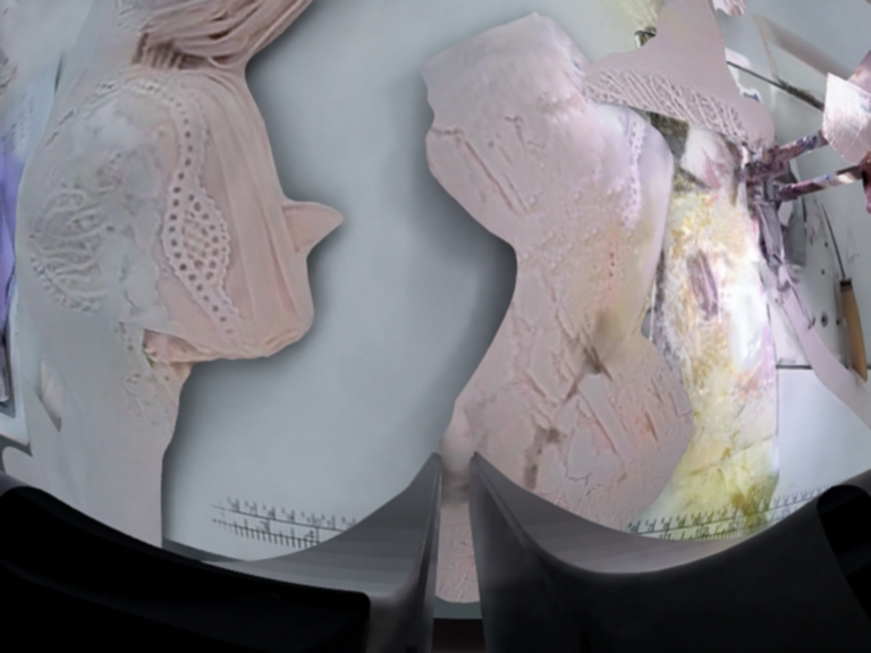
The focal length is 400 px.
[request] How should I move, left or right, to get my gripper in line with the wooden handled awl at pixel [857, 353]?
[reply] Right.
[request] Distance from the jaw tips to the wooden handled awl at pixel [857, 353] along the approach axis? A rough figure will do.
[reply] 4 cm.
